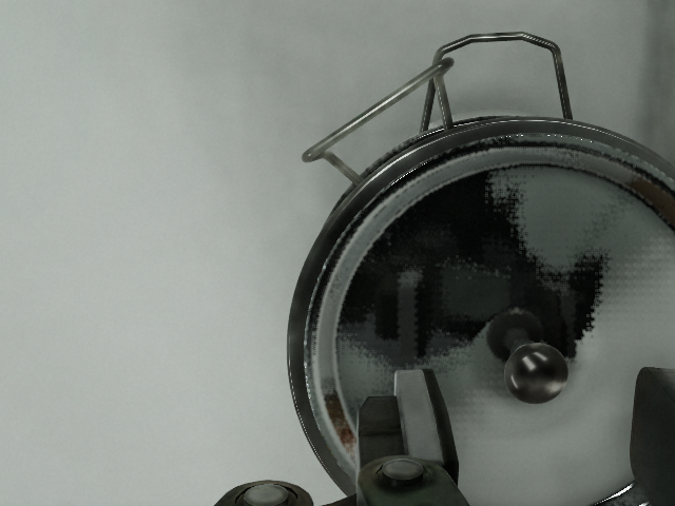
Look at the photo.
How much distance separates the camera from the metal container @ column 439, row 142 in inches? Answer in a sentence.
Judging by eye, the metal container @ column 439, row 142 is 7.2 inches from the camera.
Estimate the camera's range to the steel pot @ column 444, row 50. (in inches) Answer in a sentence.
Seen from the camera, the steel pot @ column 444, row 50 lies at a depth of 8.4 inches.
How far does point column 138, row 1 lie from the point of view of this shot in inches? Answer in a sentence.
The range from the camera to point column 138, row 1 is 11.1 inches.
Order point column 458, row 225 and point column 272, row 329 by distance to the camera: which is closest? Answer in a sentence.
Of point column 458, row 225 and point column 272, row 329, the one in front from the camera's view is point column 458, row 225.
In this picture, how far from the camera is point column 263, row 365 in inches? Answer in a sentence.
The distance between the lens and point column 263, row 365 is 11.9 inches.
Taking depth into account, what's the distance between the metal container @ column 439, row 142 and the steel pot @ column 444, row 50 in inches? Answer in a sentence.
Taking depth into account, the metal container @ column 439, row 142 and the steel pot @ column 444, row 50 are 1.6 inches apart.
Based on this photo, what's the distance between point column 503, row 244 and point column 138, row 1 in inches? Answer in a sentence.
A string stretched from point column 503, row 244 to point column 138, row 1 would measure 6.0 inches.
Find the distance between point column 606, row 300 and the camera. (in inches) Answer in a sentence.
Looking through the camera, point column 606, row 300 is about 7.5 inches away.
